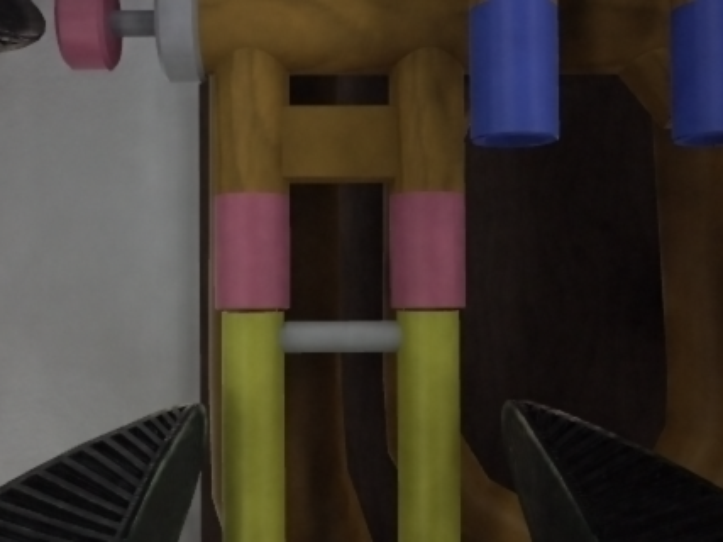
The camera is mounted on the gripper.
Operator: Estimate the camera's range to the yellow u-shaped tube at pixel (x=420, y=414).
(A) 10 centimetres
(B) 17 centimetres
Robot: B
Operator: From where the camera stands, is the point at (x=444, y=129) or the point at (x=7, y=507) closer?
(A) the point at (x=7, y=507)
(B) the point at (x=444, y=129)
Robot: A
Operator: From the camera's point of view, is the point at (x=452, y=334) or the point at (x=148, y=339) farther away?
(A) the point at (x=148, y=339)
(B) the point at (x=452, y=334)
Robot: A
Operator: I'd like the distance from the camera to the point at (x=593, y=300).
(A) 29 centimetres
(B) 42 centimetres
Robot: A
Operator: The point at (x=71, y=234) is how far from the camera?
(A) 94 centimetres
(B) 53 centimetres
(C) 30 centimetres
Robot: C
